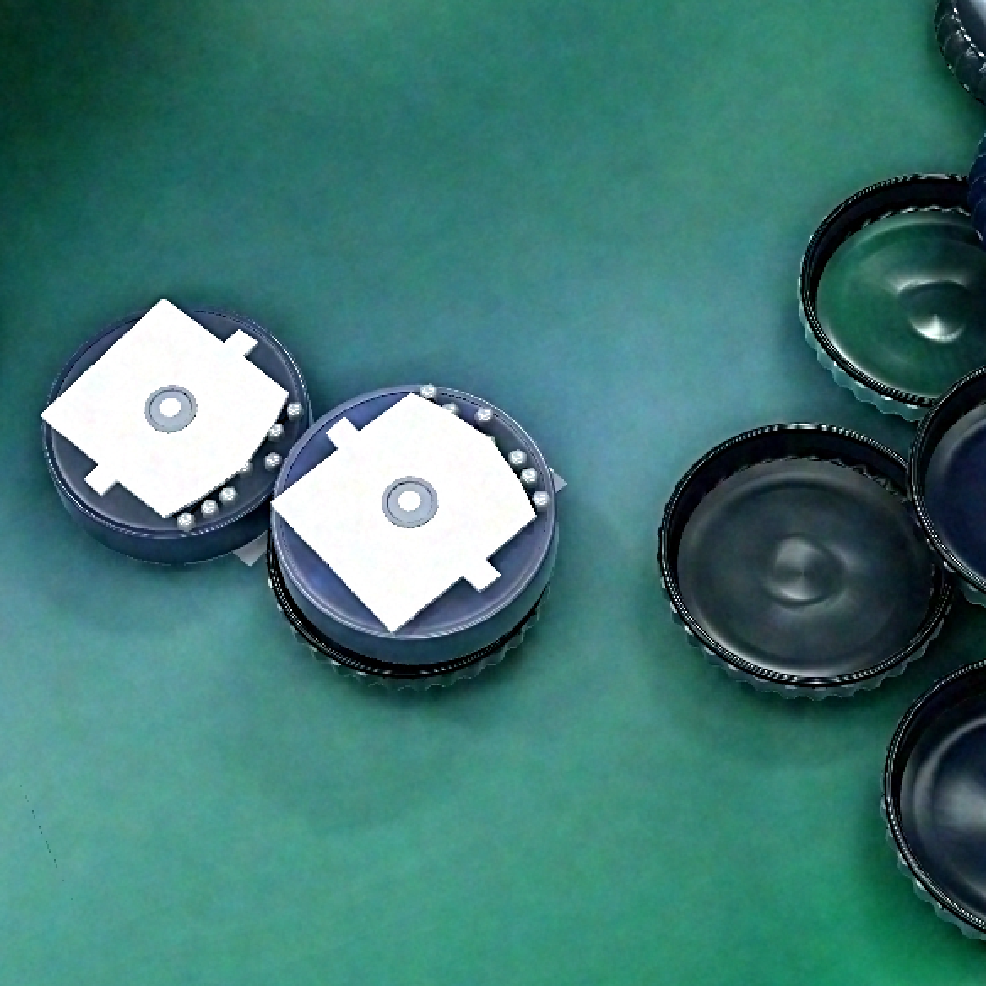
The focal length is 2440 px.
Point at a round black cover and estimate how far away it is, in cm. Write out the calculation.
Pixel: (762, 603)
Opposite edges: (749, 430), (846, 697)
Size in pixels = √((846 − 749)² + (697 − 430)²) = 284 px
Physical size ≈ 5.6 cm
Depth = focal length × physical size / size in pixels = 2440 × 5.6 / 284 = 48.1 cm
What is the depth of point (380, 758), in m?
0.46
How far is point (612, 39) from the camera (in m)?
0.54
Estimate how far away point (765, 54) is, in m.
0.53
